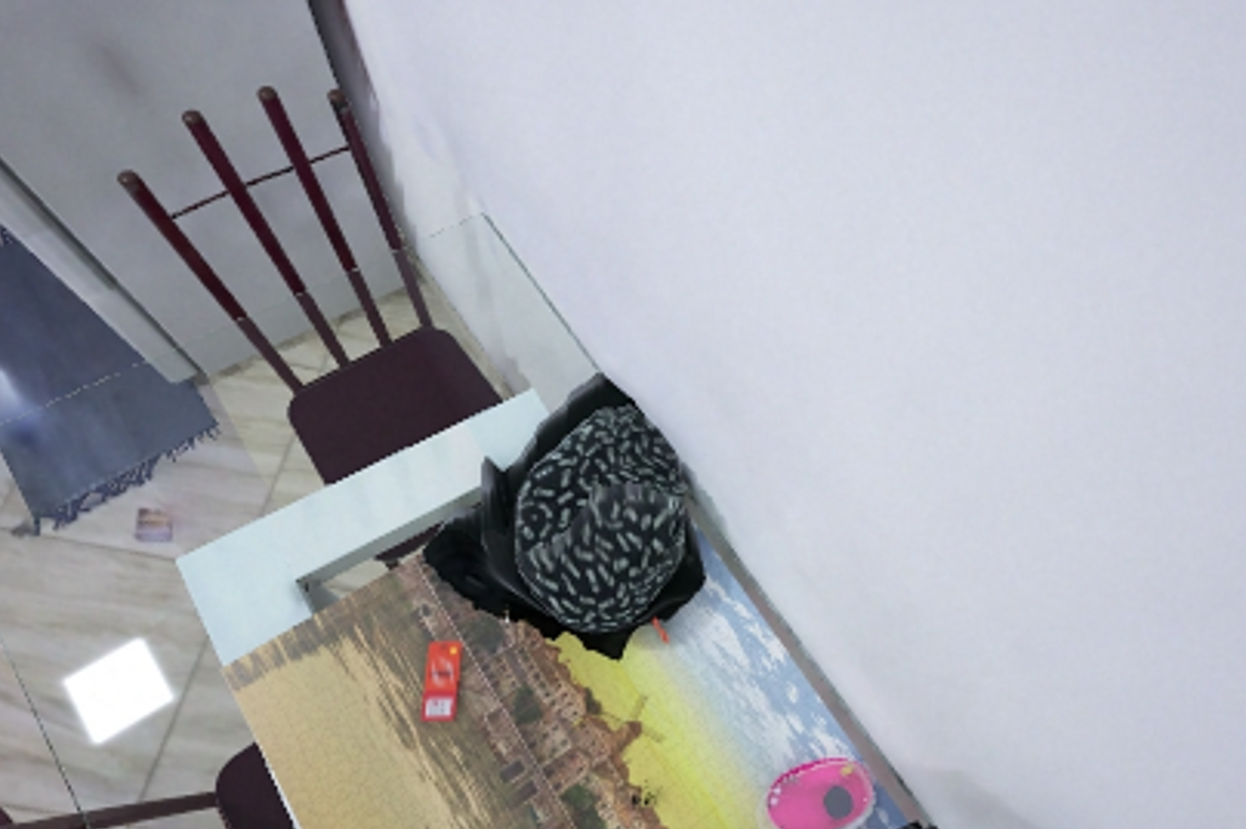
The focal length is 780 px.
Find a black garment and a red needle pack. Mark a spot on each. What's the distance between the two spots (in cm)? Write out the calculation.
Black garment: pixel (491, 537), depth ≈ 96.4 cm
Red needle pack: pixel (442, 710), depth ≈ 95.5 cm
Offset in the image plane ≈ 21.9 cm
Depth offset = 96.4 - 95.5 = 0.9 cm
Distance = √(offset in the image plane² + depth offset²) = √(21.9² + 0.9²) = 21.9 cm
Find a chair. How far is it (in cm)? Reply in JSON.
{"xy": [205, 134], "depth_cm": 98.3}
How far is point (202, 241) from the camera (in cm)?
151.2
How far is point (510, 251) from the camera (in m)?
1.23
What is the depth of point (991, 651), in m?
0.66
